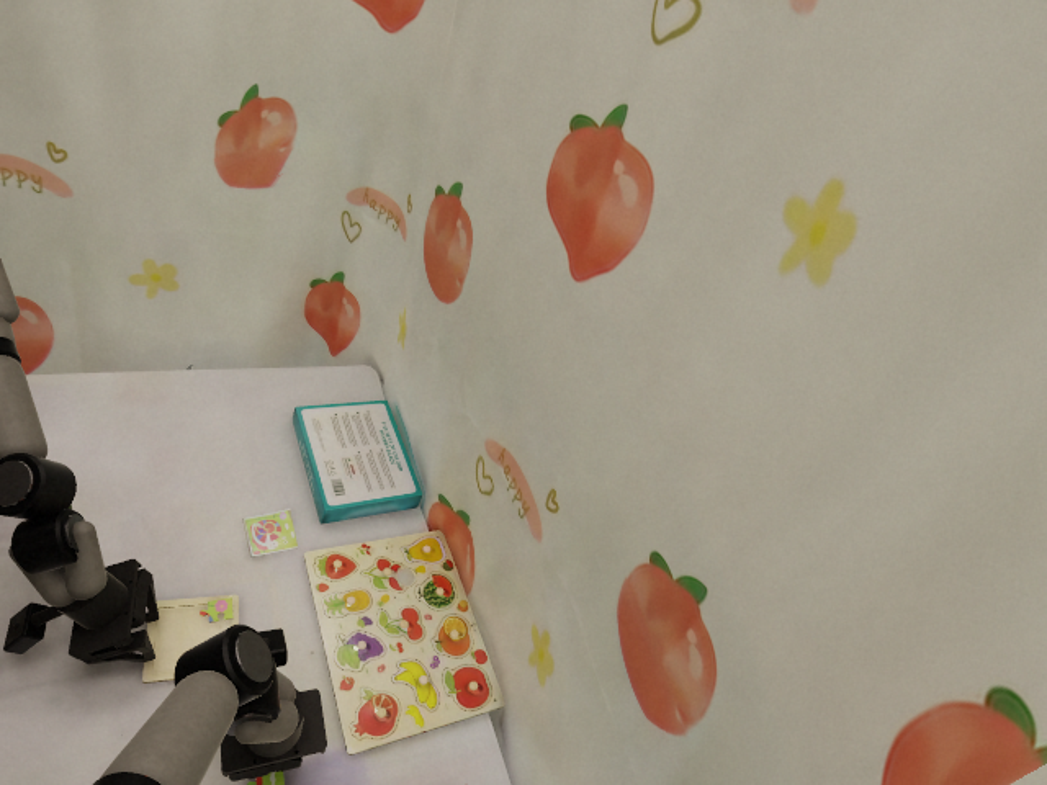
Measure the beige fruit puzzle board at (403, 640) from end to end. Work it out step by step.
Real span ~ 28.3 cm
Edges: (378, 539), (426, 732)
Span in pixels = sqrt((426 - 378)**2 + (732 - 539)**2) = 199 px
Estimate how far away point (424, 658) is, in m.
0.968
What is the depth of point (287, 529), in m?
1.055
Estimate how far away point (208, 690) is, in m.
0.564
